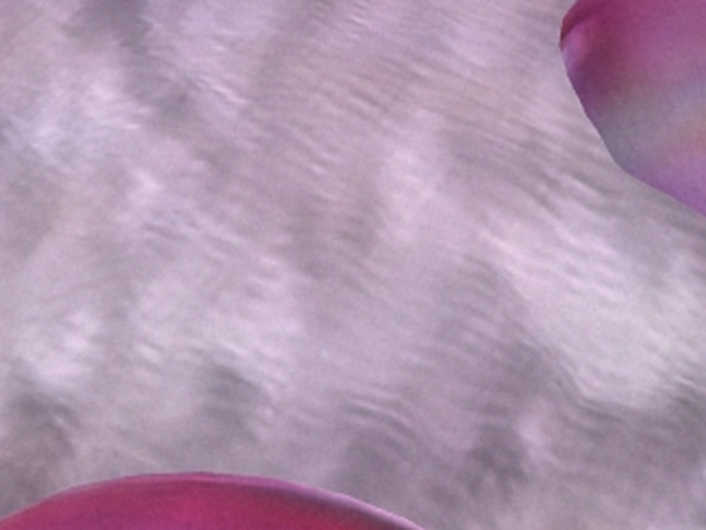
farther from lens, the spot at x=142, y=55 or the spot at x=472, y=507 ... the spot at x=142, y=55
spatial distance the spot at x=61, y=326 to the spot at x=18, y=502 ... 0.6 inches
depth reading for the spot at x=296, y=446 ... 4.7 inches
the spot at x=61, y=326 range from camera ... 4.9 inches
